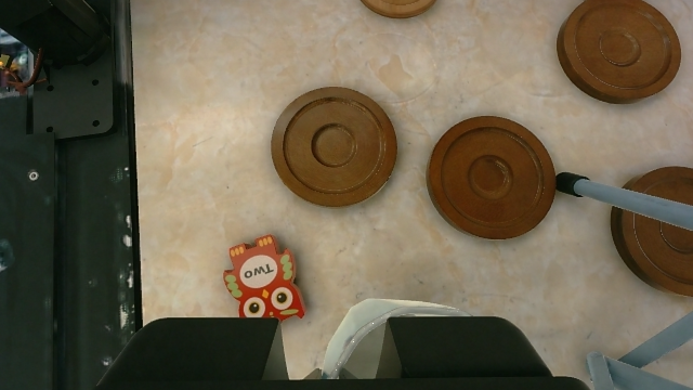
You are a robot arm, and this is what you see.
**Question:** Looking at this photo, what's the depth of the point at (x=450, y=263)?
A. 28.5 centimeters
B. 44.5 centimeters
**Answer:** A

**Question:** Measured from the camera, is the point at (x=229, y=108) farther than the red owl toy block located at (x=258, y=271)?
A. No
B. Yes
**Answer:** B

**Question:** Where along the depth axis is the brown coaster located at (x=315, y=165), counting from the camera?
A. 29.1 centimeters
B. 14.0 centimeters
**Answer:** A

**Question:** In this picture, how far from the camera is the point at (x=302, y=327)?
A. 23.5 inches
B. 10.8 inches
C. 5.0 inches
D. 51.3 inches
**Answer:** B

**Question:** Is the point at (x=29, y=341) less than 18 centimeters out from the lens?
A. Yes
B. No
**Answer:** B

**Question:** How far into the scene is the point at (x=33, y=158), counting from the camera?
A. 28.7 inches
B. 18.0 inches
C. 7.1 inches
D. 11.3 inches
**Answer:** D

